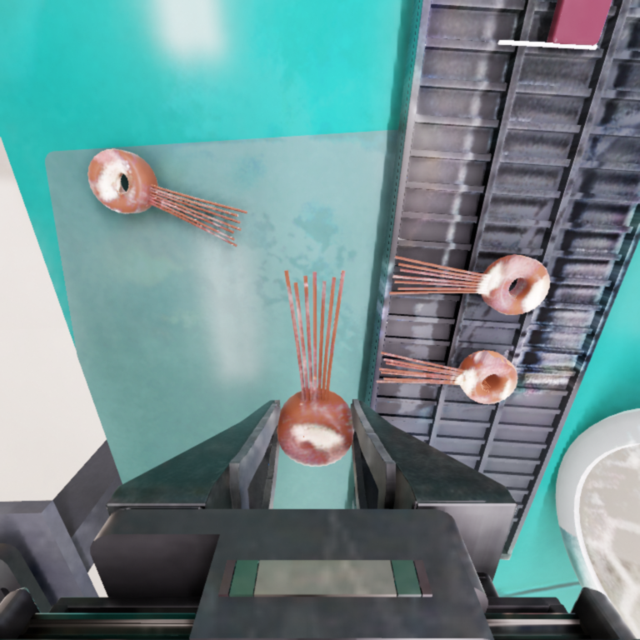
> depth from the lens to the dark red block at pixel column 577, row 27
The estimated depth of the dark red block at pixel column 577, row 27 from the camera is 13.8 cm.
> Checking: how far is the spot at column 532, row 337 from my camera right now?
From the viewpoint of this photo, the spot at column 532, row 337 is 20.5 cm away.
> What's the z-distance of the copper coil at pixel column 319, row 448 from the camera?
Measured from the camera, the copper coil at pixel column 319, row 448 is 13.2 cm away.
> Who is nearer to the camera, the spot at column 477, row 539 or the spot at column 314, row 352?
Depth-wise, of the spot at column 477, row 539 and the spot at column 314, row 352, the nearer is the spot at column 477, row 539.
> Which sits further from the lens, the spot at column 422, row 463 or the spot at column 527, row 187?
Between the spot at column 422, row 463 and the spot at column 527, row 187, the one that lies farther from the camera is the spot at column 527, row 187.
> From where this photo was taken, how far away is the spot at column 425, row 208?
Along the camera's viewing axis, the spot at column 425, row 208 is 17.7 cm out.
